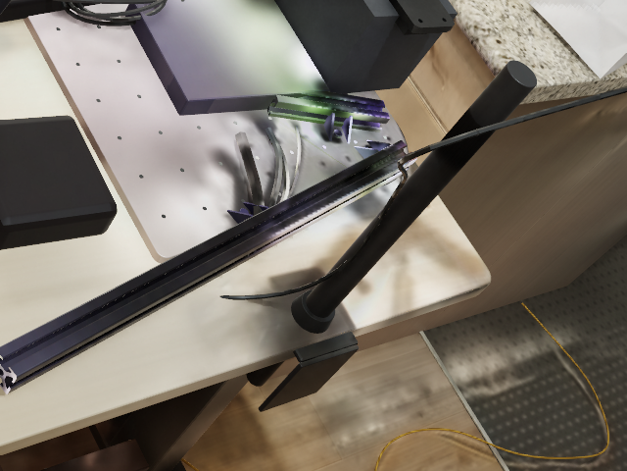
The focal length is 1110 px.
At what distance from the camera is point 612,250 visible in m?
2.852

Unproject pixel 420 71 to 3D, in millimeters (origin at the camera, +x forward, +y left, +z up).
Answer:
(1594, -154, 236)

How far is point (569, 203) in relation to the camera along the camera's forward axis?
6.797ft

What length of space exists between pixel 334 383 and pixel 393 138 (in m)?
0.889

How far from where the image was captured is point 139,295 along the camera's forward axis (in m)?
0.996

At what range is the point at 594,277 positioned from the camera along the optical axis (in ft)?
9.003

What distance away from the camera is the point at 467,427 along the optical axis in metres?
2.232

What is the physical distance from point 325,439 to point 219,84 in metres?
1.001

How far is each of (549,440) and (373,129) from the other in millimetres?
1220

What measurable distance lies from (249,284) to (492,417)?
51.19 inches

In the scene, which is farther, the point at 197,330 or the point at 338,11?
the point at 338,11

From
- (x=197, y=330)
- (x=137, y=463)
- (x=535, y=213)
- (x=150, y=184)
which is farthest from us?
(x=535, y=213)

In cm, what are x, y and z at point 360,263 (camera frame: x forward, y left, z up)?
(103.3, -4.3, -2.6)

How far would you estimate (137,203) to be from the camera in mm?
1079

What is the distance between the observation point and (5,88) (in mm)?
1100

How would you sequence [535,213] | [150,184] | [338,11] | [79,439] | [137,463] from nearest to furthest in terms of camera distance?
[150,184], [338,11], [137,463], [79,439], [535,213]

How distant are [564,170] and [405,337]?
575 millimetres

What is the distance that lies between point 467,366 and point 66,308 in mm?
1478

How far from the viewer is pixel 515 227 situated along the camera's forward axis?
2024 mm

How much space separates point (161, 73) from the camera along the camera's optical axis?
1197 millimetres

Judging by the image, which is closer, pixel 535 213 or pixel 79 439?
pixel 79 439

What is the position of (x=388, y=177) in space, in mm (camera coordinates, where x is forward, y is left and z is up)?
(1287, -87, 68)
